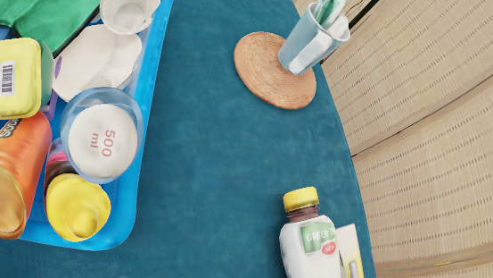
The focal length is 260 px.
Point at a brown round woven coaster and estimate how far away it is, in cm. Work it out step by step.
Position in the image: (250, 49)
Endpoints: (243, 37), (305, 106)
Size in the image = √((305 − 243)² + (106 − 37)²) = 93 px
Actual size ≈ 15.3 cm
Distance from the camera = focal length × actual size ÷ size in the image = 260 × 15.3 ÷ 93 = 42.8 cm
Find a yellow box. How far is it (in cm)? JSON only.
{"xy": [2, 68], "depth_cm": 16.5}
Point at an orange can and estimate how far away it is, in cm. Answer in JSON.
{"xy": [15, 173], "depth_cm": 11.9}
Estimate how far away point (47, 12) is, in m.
0.24
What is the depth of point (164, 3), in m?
0.28
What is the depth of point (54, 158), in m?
0.17
